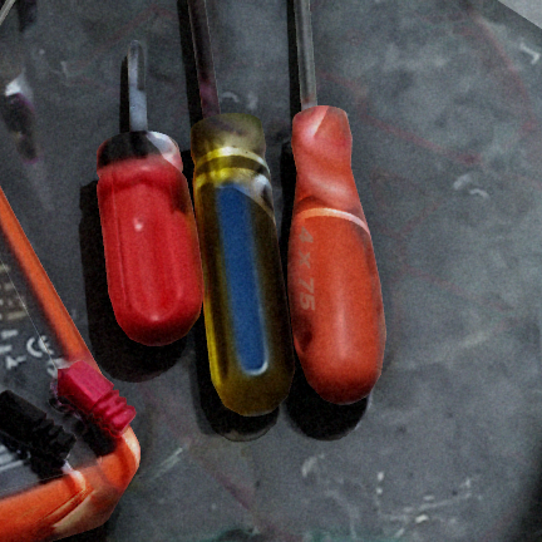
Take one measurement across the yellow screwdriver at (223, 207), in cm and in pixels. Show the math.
Real size ≈ 2.4 cm
Opposite edges: (195, 211), (273, 202)
Size in the image = √((273 − 195)² + (211 − 202)²) = 79 px
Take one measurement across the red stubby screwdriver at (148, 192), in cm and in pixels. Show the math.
Real size ≈ 2.7 cm
Opposite edges: (98, 198), (188, 188)
Size in the image = √((188 − 98)² + (198 − 188)²) = 91 px
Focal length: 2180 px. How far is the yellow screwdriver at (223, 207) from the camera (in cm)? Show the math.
Distance = focal length × real size / size in the image = 2180 × 2.4 / 79 = 66.2 cm
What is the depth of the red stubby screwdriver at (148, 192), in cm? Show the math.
Distance = focal length × real size / size in the image = 2180 × 2.7 / 91 = 64.7 cm
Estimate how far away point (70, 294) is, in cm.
66.9
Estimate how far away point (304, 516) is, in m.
0.645
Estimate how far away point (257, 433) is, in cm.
65.5
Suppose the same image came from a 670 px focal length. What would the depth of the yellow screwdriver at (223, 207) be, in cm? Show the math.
Distance = focal length × real size / size in the image = 670 × 2.4 / 79 = 20.4 cm
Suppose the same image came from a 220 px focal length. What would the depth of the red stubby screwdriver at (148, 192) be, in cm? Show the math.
Distance = focal length × real size / size in the image = 220 × 2.7 / 91 = 6.5 cm
